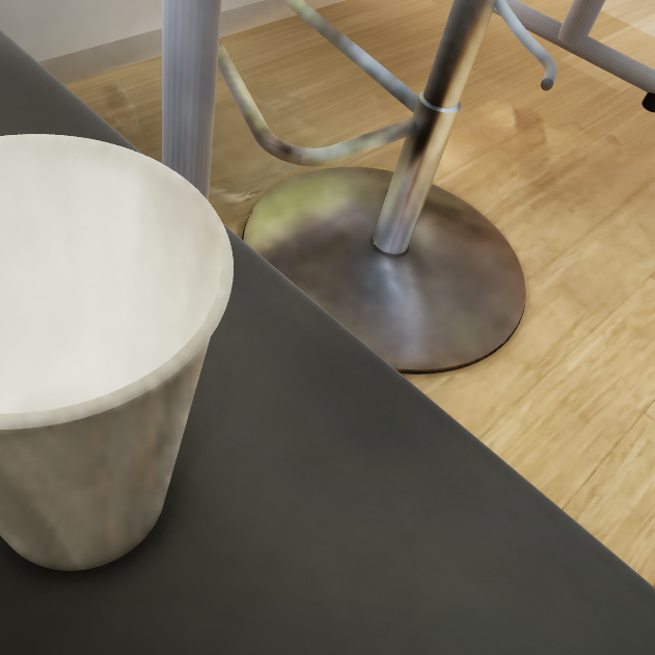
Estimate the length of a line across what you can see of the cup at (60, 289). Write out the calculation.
Real size ≈ 12.7 cm
Edge pixels: (60, 135), (60, 569)
Size in the image = 569 − 135 = 434 px
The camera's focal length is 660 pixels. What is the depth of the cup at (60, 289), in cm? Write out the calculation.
Distance = focal length × real size / size in the image = 660 × 12.7 / 434 = 19.3 cm
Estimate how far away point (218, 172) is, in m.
1.230
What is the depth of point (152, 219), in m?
0.181
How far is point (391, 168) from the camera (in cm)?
131.7
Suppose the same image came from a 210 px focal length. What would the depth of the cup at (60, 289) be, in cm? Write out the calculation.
Distance = focal length × real size / size in the image = 210 × 12.7 / 434 = 6.1 cm
